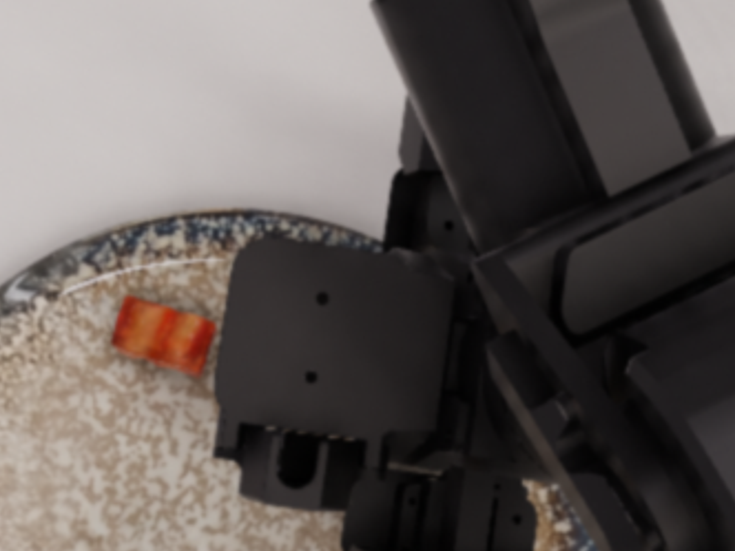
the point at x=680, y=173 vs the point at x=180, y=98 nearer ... the point at x=680, y=173
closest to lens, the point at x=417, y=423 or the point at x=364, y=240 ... the point at x=417, y=423
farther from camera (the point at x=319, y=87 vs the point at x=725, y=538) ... the point at x=319, y=87
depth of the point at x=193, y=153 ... 518 mm
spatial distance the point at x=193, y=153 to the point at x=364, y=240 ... 89 mm
